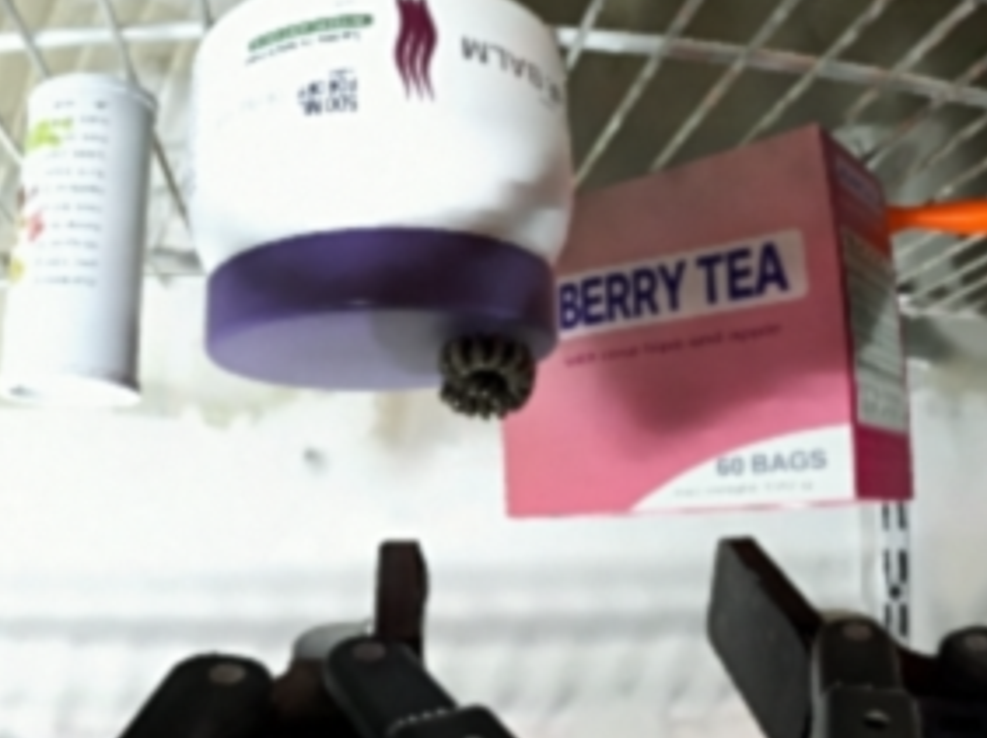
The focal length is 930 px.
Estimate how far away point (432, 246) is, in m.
0.19
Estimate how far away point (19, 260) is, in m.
0.24
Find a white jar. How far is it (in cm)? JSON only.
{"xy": [313, 113], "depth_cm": 19.3}
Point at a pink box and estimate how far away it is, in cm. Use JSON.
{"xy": [775, 313], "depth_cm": 28.0}
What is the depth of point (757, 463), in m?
0.28
